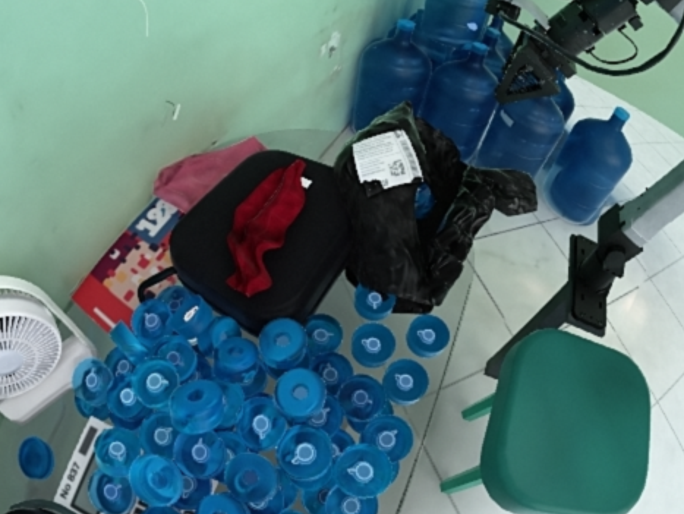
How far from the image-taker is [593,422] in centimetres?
46.6

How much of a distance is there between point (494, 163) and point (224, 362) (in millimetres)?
1210

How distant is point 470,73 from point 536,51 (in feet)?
3.10

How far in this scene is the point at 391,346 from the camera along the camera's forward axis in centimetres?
50.1

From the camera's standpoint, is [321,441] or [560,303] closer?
[321,441]

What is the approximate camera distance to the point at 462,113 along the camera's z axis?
1.24m

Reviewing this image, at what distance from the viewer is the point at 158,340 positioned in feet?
1.43

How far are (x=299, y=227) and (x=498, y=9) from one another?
1.211 ft

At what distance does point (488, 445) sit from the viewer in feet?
1.57

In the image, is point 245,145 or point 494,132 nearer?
point 245,145

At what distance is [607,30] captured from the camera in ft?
1.01

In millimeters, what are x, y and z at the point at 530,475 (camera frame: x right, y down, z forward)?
(248, 295, 420)

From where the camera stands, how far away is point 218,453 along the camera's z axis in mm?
363

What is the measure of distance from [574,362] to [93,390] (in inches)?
27.53

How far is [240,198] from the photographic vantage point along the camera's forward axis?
0.53 meters

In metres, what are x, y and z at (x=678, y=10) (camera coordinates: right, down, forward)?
(0.340, -0.271, 0.238)

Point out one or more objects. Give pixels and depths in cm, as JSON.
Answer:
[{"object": "black plastic bag", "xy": [396, 144], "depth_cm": 54.1}, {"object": "blue cap", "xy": [151, 321], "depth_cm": 46.3}, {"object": "green plastic stool", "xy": [564, 396], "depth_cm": 49.4}]

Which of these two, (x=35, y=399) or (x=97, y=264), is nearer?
(x=35, y=399)
